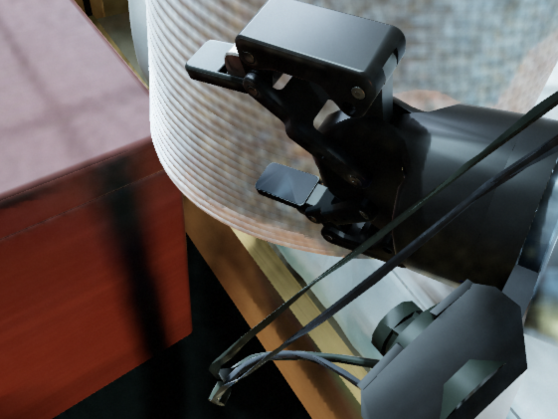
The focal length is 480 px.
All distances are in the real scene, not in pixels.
<question>How far from pixel (426, 81) is pixel (17, 5)?</question>
<answer>Approx. 24.3 in</answer>
<question>In this picture, how far from the camera is pixel (554, 381)?</question>
<answer>Approx. 16.1 in</answer>
<question>Say the depth of pixel (426, 81).</question>
<answer>Approx. 11.9 in</answer>
<question>For this image, determine the depth of pixel (17, 5).</question>
<answer>Approx. 26.7 in</answer>
<question>What depth would a depth sensor at the camera report for pixel (23, 380)?</question>
<answer>Approx. 30.1 in</answer>
<question>I'd like the distance from the camera to pixel (255, 206).</question>
<answer>Approx. 16.7 in</answer>
